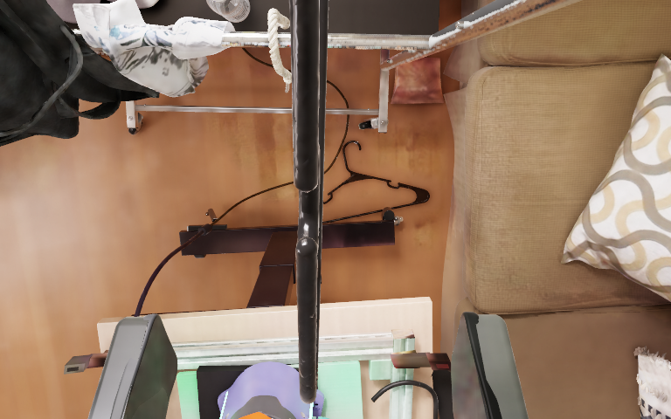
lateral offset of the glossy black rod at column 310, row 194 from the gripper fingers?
0.3 cm to the left

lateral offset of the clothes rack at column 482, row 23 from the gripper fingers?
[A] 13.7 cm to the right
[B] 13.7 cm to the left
[A]

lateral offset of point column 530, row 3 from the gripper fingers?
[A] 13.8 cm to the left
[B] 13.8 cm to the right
[B]

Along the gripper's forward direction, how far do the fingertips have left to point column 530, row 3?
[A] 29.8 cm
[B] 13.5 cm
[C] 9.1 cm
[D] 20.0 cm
[A]

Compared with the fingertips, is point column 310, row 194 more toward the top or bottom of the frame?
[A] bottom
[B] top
[B]

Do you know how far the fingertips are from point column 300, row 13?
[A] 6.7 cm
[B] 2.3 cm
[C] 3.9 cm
[A]

